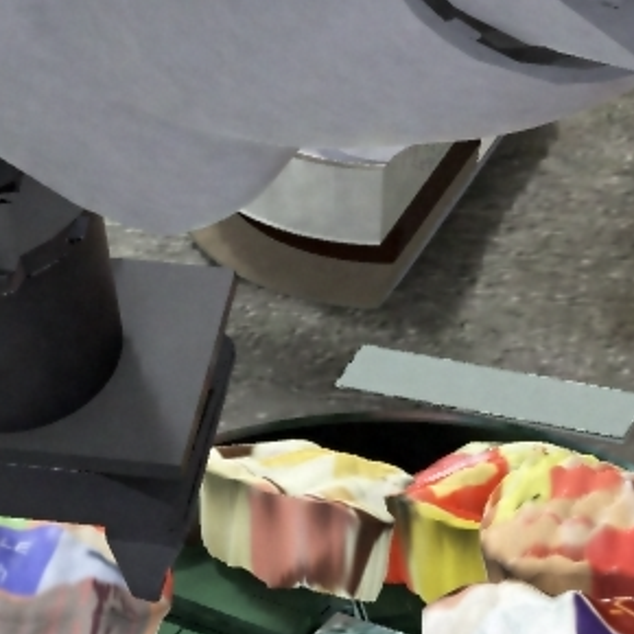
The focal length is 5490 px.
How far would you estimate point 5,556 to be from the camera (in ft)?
4.633

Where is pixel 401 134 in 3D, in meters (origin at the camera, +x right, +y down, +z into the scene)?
(0.016, -0.034, 1.034)

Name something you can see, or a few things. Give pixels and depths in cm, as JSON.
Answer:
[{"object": "flat grey strip", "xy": [372, 366], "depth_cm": 173.9}]

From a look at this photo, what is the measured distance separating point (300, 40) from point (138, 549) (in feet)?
1.254

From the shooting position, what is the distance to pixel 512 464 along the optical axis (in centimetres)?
153.9

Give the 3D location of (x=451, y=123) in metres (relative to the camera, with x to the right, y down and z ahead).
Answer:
(0.025, -0.036, 1.019)

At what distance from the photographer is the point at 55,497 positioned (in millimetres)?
1363

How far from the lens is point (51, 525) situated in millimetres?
1418

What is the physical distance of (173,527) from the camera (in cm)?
136.2

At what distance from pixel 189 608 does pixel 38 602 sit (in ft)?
0.513

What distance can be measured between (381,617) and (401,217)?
0.258 meters

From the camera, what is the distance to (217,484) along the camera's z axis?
1.557 metres

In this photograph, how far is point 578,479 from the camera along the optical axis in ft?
4.920

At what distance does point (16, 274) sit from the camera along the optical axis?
4.265ft

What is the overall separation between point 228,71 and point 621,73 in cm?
8.7
